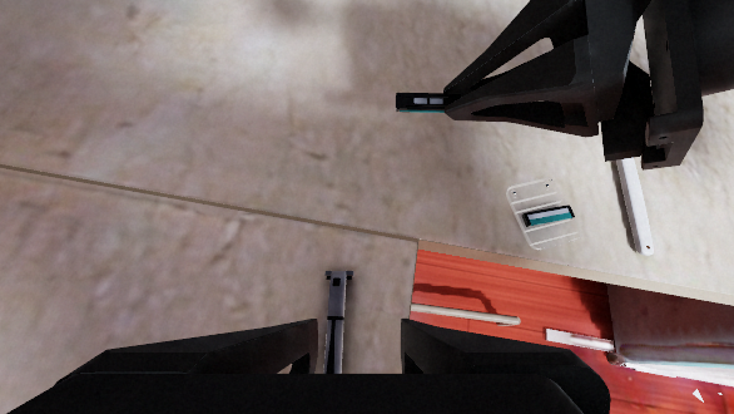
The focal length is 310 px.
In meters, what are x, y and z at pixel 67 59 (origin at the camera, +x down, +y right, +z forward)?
(-0.137, -0.279, 0.300)

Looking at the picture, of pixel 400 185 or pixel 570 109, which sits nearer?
pixel 570 109

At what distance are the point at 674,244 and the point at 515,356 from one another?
299 millimetres

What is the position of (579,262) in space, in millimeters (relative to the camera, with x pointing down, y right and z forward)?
(43, 164, 234)

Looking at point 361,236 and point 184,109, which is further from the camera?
point 184,109

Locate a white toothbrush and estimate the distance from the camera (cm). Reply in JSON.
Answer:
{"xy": [644, 228], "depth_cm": 23.8}

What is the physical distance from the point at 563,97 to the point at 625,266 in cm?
18.1

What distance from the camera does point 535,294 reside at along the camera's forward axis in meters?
0.828

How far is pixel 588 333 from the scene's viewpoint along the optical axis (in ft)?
2.593

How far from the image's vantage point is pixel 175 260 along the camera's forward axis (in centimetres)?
22.7

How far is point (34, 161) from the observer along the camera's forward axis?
0.842 feet

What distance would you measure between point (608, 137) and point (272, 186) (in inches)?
8.69

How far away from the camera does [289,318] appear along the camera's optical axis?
0.699ft

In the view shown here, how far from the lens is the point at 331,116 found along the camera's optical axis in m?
0.283

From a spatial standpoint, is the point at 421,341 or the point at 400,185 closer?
the point at 421,341

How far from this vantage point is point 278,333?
75 millimetres

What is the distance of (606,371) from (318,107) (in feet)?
3.104

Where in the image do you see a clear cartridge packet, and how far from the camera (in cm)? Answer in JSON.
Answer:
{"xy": [547, 205], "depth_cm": 24.9}

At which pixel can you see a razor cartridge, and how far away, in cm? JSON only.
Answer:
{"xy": [430, 99], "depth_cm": 19.2}

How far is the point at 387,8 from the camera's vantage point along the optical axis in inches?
13.49
